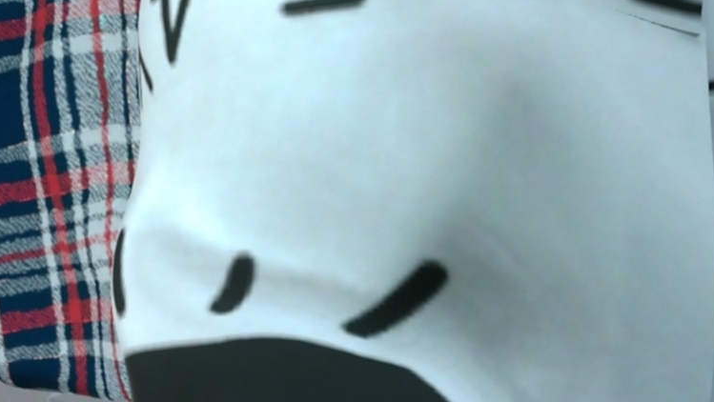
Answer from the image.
Where along the depth axis is the surface at x=493, y=104, counting from the camera, in mm?
85 mm
Need depth of the surface at x=264, y=187 from the camera. (in mm)
96 mm
distance camera the surface at x=28, y=253
(in mm)
363 mm
Not the pixel distance, the real one: how far is the surface at x=175, y=80 from the surface at x=28, y=253, in mm?
278 mm
What's the 3D distance the surface at x=189, y=186 to the surface at x=68, y=349, in mm?
272 mm
distance camera the surface at x=621, y=246
(in mm)
84 mm
Depth estimate for the surface at x=68, y=349, please. (in mm)
358 mm
More than 40 mm between the camera and the surface at x=175, y=80? Yes or no?
yes
